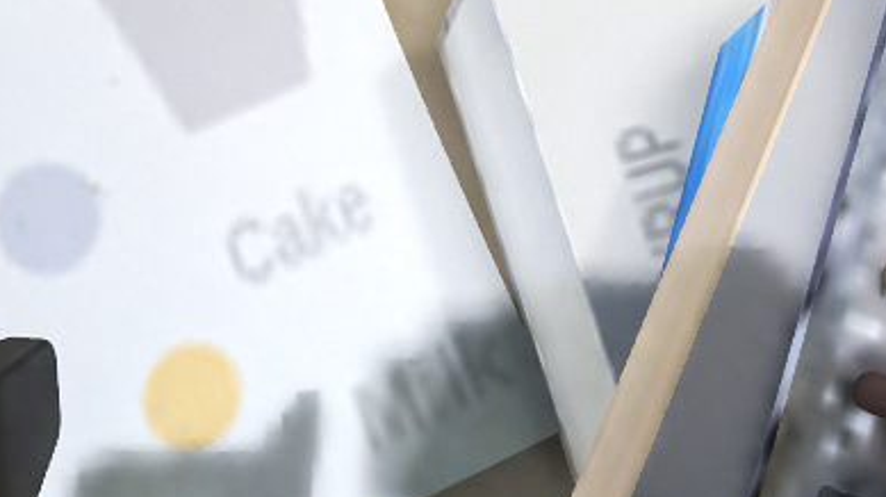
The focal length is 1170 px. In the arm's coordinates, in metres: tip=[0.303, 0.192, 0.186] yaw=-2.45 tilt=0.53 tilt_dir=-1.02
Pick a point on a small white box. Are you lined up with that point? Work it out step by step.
Small white box: pixel (727, 333)
Spot straight below the gripper: (403, 427)
Error right in the image ≈ 0.037 m
Error up in the image ≈ 0.015 m
Image right, in the arm's axes = (cos(yaw), sin(yaw)) = (cos(-2.45), sin(-2.45)) = (-0.770, -0.638)
Image up, in the arm's axes = (-sin(yaw), cos(yaw)) = (0.638, -0.770)
Move = error right × image right + error up × image up = 0.037 × (-0.770, -0.638) + 0.015 × (0.638, -0.770) = (-0.019, -0.035) m
New position = tip + move = (0.303, 0.192) + (-0.019, -0.035) = (0.284, 0.157) m
Distance to move = √((-0.019)² + (-0.035)²) = 0.040 m
Lined up (within 0.02 m)? 0.040 ≥ 0.02, so no
